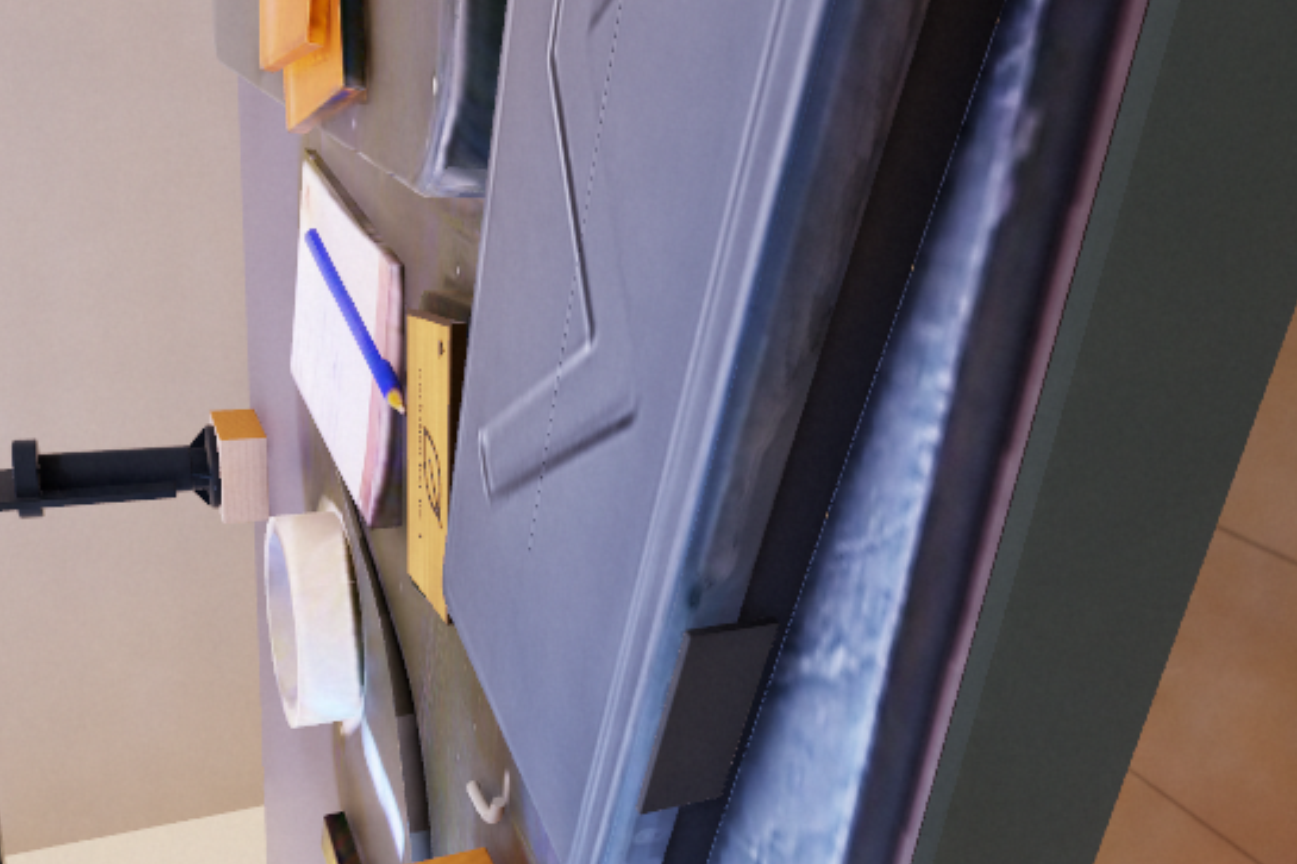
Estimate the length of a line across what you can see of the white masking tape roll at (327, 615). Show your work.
Real size ≈ 8.5 cm
Edge pixels: (304, 514), (325, 723)
Size in the image = √((325 - 304)² + (723 - 514)²) = 210 px
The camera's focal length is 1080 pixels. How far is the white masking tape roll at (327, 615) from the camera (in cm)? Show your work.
Depth = focal length · real size / size in the image = 1080 · 8.5 / 210 = 43.7 cm
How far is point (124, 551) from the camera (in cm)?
117.1
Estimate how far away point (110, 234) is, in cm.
104.5
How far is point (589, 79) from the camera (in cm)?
14.7
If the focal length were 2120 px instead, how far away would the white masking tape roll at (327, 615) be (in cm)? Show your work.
Depth = focal length · real size / size in the image = 2120 · 8.5 / 210 = 85.8 cm
